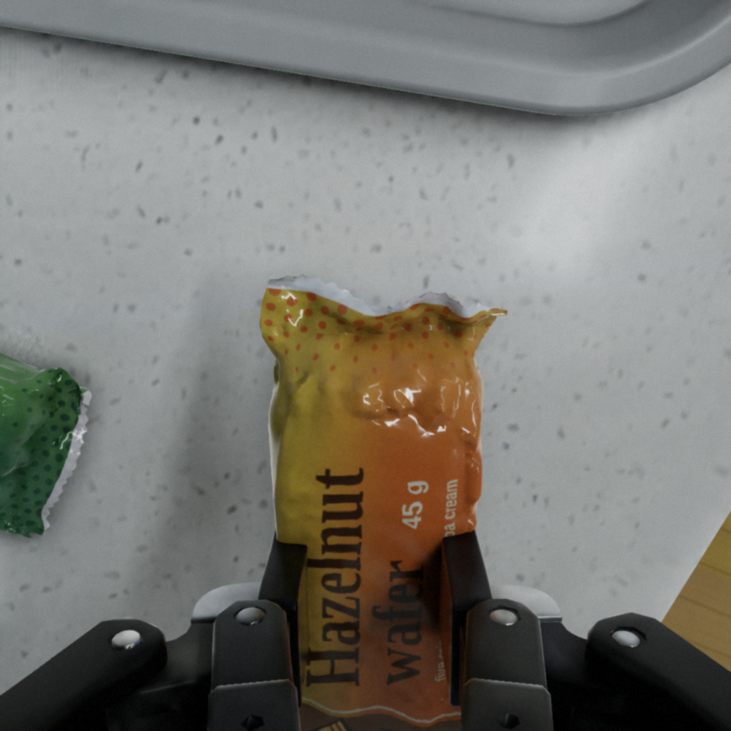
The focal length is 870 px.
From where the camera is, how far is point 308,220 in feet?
0.728

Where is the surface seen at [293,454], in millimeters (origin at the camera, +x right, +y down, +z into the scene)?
(-14, 17, 164)

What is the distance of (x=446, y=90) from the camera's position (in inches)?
7.67

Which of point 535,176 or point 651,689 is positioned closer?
point 651,689

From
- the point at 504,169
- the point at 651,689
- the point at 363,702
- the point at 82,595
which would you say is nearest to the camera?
the point at 651,689

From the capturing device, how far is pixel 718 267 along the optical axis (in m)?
0.226

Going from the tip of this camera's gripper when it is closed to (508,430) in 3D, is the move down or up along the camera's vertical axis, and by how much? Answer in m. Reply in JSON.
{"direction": "up", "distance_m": 0.023}

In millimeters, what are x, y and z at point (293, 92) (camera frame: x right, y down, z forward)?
(-18, -67, 213)

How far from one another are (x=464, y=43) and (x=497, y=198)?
0.042m

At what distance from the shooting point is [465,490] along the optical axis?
0.555 ft

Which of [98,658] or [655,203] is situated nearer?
[98,658]

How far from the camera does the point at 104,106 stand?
8.41 inches

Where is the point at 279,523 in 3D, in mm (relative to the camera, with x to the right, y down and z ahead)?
(-17, 31, 169)

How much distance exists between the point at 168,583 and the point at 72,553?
2.9 centimetres

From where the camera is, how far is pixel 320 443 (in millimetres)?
163

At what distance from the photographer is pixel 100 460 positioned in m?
0.241

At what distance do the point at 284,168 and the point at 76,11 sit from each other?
0.192 feet

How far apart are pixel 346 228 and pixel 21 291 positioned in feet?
0.285

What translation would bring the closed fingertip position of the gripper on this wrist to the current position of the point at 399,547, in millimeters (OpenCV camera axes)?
(5, -5, -17)

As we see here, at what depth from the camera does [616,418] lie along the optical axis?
0.238 metres

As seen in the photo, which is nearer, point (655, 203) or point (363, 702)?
point (363, 702)

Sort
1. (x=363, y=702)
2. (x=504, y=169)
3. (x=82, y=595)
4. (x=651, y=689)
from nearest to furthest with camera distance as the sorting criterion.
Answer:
(x=651, y=689) < (x=363, y=702) < (x=504, y=169) < (x=82, y=595)

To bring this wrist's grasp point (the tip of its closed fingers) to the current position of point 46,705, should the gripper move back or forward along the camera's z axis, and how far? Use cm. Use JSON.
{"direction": "back", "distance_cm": 6.7}

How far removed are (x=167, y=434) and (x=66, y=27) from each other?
0.105 meters

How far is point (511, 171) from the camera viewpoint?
218mm

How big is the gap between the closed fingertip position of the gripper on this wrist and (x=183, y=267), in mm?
91

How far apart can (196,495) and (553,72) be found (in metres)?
0.145
